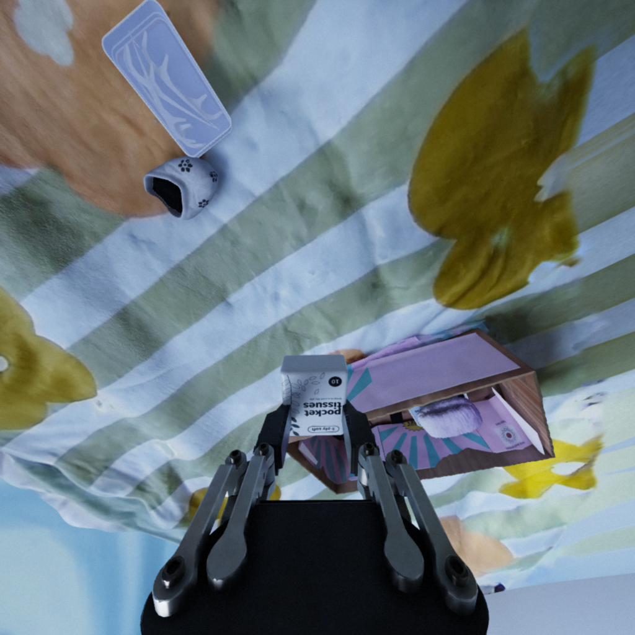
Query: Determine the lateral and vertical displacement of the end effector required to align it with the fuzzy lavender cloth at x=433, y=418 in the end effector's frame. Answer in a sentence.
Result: That's 16.9 cm to the right and 10.6 cm down.
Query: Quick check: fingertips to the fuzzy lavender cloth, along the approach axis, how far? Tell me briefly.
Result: 11.9 cm.
